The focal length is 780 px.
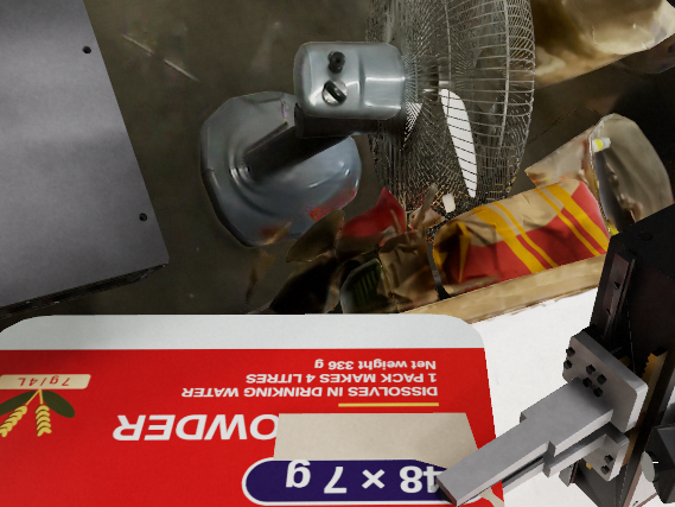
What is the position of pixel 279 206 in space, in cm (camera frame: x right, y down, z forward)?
(-10.2, -8.4, 144.2)

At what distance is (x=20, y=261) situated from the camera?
89.0cm

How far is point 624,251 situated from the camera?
29.0 centimetres

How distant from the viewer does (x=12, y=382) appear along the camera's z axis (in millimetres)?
356

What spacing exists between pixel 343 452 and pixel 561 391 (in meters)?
0.095

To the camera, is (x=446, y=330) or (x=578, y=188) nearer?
(x=446, y=330)

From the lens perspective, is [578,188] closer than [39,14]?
Yes

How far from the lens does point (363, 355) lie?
1.174 ft

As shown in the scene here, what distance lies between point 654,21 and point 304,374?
4.499 ft

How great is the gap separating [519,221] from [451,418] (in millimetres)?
423

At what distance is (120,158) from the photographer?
96.4cm

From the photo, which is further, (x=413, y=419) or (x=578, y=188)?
(x=578, y=188)

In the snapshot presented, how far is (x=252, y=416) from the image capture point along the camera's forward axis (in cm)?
33.4

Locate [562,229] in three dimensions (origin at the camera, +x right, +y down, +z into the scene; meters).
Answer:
(0.214, -0.022, 0.728)

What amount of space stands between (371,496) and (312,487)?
2.4cm

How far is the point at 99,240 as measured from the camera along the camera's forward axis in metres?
0.933

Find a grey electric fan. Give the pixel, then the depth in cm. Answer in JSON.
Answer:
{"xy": [263, 153], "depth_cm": 136.0}

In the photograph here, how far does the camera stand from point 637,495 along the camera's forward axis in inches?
14.08
